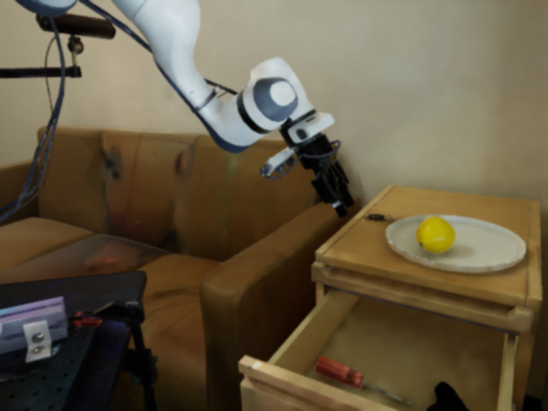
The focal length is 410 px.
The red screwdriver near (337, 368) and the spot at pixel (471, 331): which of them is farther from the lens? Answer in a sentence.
The spot at pixel (471, 331), it's more distant.
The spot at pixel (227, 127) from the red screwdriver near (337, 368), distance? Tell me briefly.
Best guess: 49.6 cm.
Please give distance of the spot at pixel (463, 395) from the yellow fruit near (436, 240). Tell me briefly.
Straight line: 27.4 cm.
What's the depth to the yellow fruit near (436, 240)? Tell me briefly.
Roughly 78.2 cm from the viewpoint.
